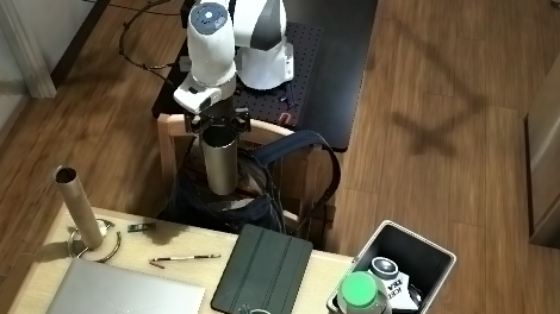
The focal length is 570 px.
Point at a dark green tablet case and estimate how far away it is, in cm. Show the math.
Location: (266, 271)
Endpoints: (226, 264), (298, 288)
Apparent size = sqrt((298 - 226)^2 + (288 - 264)^2) = 76 px
Physical size: about 18.9 cm
Depth = focal length * physical size / apparent size = 570 * 18.9 / 76 = 141.8 cm
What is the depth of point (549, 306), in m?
2.19
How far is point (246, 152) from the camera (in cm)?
150.4
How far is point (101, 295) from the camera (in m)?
1.36
